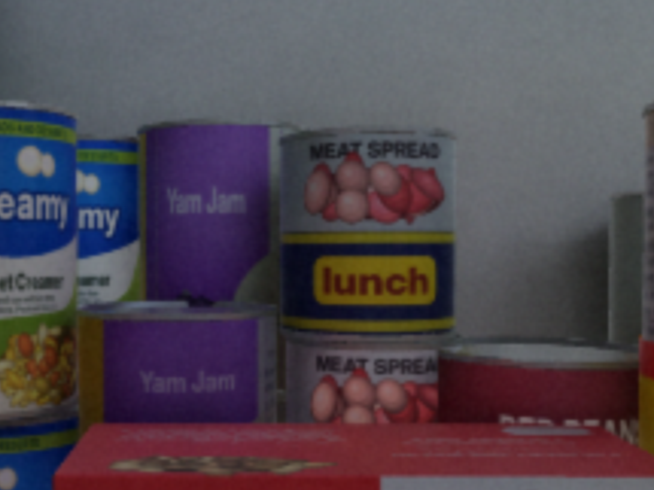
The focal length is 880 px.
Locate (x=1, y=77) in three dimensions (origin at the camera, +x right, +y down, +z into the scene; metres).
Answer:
(-0.172, -0.088, 0.446)

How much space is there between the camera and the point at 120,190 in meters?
0.39

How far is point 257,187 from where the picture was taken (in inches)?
14.13

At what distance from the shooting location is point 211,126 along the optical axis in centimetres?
35.4

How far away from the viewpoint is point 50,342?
0.31 meters

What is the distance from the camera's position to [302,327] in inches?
12.12

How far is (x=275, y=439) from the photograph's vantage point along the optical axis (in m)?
0.25

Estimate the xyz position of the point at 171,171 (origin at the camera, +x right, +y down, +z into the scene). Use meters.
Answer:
(-0.065, -0.030, 0.358)

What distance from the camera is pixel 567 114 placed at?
468 millimetres

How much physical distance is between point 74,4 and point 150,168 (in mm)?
137

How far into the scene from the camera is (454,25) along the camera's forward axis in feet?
1.52

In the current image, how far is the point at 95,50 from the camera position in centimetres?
45.0

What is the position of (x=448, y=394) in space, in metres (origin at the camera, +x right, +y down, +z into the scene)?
(0.038, 0.050, 0.300)
